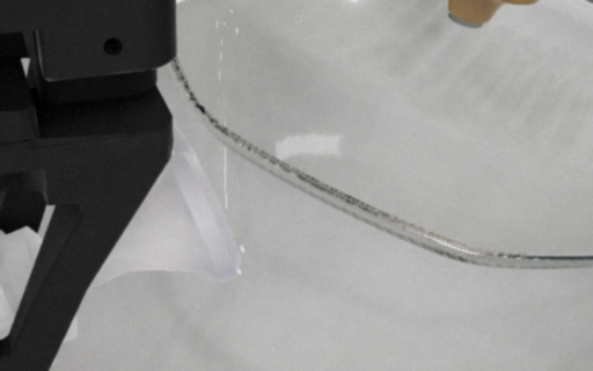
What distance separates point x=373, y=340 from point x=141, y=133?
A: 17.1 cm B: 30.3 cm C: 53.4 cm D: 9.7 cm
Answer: B: 30.3 cm
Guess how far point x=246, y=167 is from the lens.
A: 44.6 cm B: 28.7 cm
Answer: A: 44.6 cm
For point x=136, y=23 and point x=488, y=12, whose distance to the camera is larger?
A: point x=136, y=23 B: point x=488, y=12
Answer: B: point x=488, y=12
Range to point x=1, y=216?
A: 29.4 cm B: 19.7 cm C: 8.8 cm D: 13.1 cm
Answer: B: 19.7 cm
